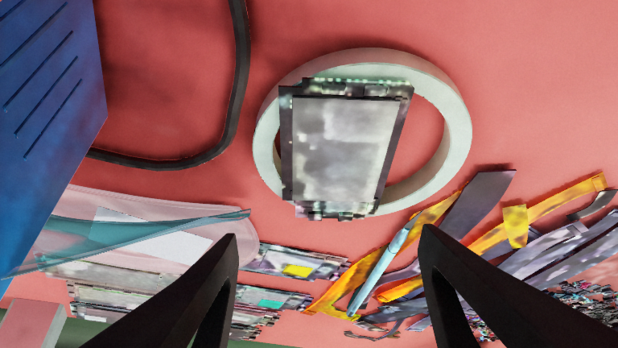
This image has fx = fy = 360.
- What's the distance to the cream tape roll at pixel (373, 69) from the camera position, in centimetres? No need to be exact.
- Estimated at 13 centimetres.
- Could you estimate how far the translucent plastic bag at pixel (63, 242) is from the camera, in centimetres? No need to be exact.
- Roughly 13 centimetres from the viewpoint.
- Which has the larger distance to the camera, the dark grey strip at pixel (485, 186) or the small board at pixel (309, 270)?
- It would be the small board.
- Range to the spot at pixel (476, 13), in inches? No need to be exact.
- Roughly 5 inches.
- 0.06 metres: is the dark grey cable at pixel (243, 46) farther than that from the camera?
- yep
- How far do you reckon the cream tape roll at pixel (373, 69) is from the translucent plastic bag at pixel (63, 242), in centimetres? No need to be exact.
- approx 13 centimetres
